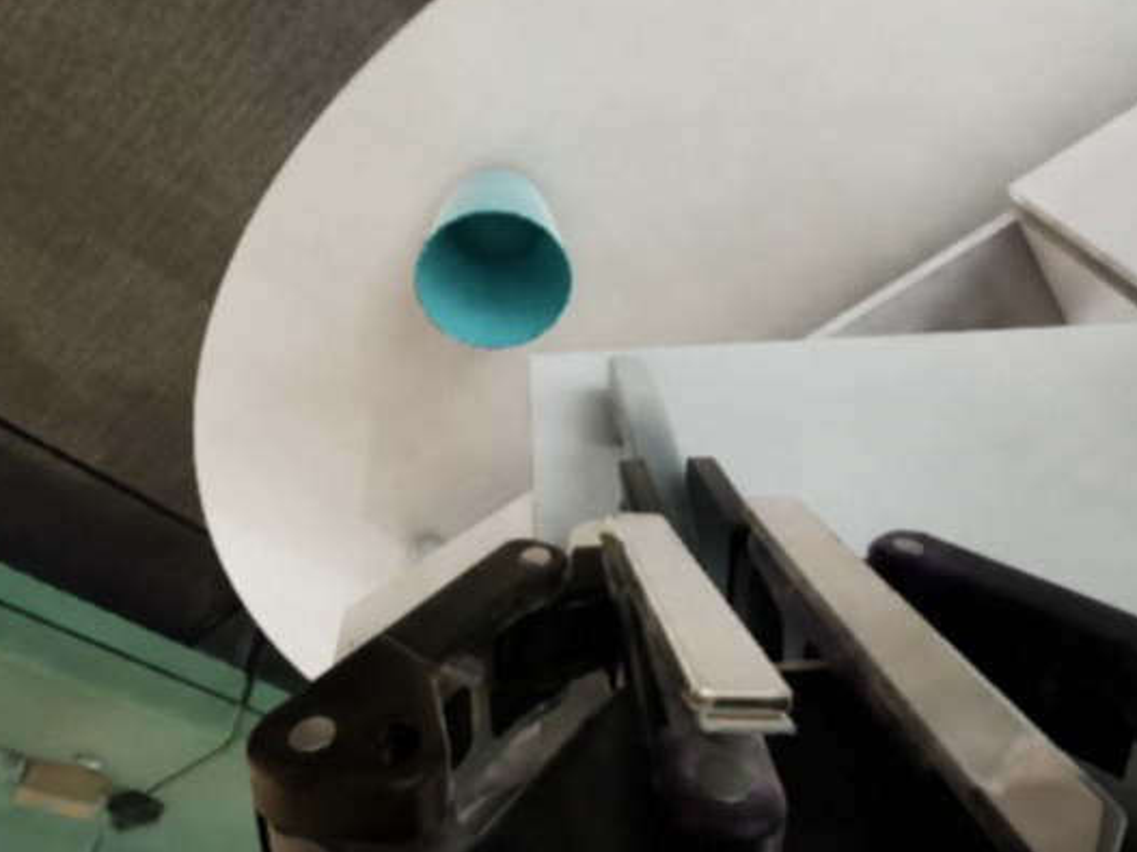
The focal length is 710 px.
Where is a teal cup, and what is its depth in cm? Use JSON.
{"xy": [501, 268], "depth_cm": 42.7}
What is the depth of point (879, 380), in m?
0.243
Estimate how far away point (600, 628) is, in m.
0.118
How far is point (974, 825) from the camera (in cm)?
6.5
